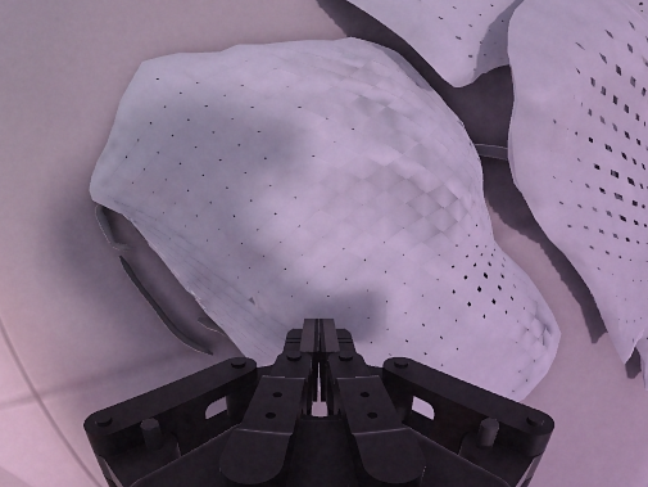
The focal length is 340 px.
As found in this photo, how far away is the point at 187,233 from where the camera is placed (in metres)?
0.157

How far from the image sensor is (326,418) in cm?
8.0

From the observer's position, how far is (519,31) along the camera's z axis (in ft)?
0.390

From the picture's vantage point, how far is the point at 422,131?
14.6cm

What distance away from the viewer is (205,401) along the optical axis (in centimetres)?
8.6

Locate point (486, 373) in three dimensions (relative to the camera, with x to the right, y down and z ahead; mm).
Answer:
(91, 70, 165)

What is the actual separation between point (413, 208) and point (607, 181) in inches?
4.81

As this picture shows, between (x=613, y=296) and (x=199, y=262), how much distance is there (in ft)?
0.800

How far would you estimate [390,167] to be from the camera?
146 mm

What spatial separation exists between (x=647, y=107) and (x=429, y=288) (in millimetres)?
185

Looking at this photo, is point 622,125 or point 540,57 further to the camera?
point 622,125

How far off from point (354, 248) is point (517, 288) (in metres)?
0.096

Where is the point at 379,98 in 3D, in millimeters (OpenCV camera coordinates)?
(26, -66, 145)

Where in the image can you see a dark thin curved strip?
(166, 319)

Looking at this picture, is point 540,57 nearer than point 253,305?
Yes

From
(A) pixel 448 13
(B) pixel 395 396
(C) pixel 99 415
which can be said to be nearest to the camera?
(C) pixel 99 415

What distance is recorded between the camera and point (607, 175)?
144mm

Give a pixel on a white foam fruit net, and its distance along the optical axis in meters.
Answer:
(418, 139), 0.145 meters

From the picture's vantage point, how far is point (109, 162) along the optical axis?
0.157 metres
